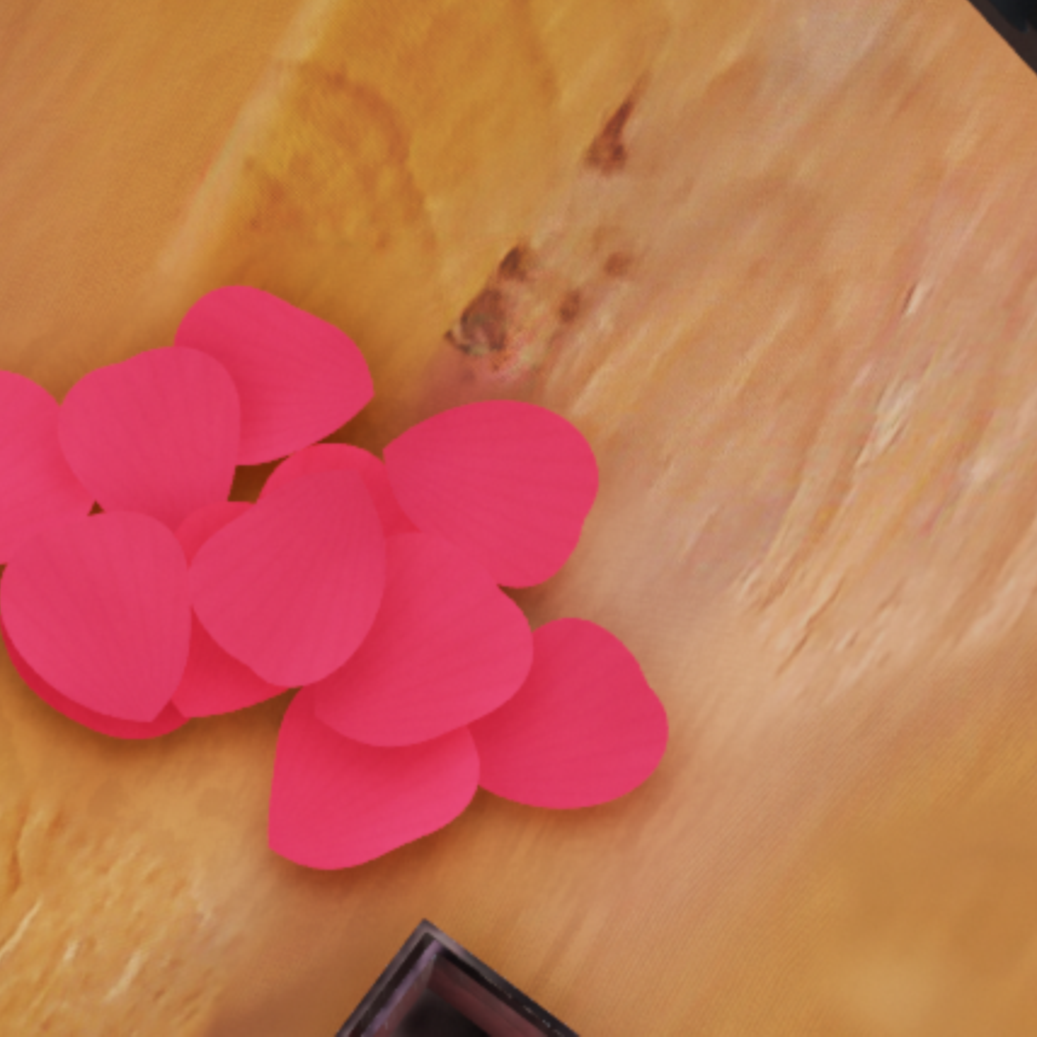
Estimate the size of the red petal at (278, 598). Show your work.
Physical span ≈ 3.6 cm
Endpoints: (218, 643), (379, 525)
Apparent span = √((379 - 218)² + (643 - 525)²) = 200 px
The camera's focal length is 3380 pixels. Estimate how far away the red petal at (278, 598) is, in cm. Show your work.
Distance from the camera = focal length × physical span / apparent span = 3380 × 3.6 / 200 = 60.8 cm
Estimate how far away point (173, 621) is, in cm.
61.9
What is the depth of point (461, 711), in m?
0.617
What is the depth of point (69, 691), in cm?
61.6
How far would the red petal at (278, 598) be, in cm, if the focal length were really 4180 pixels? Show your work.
Distance from the camera = focal length × physical span / apparent span = 4180 × 3.6 / 200 = 75.2 cm
